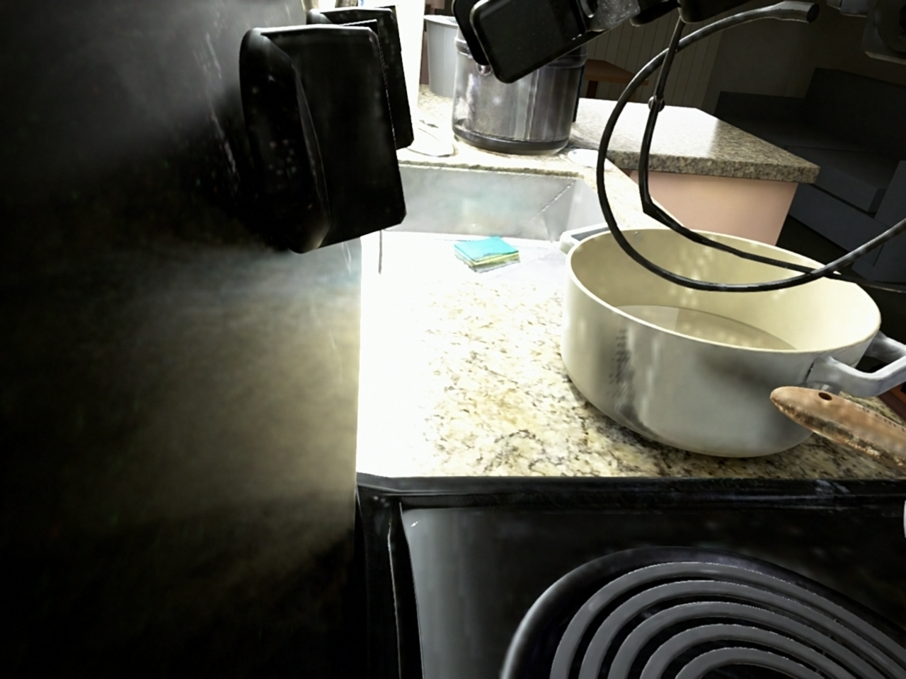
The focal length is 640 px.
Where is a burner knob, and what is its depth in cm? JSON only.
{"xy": [300, 161], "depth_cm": 11.7}
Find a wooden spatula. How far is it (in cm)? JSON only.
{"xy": [839, 425], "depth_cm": 31.2}
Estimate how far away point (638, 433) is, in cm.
52.4
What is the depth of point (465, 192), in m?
1.219
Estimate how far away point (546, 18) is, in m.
0.172
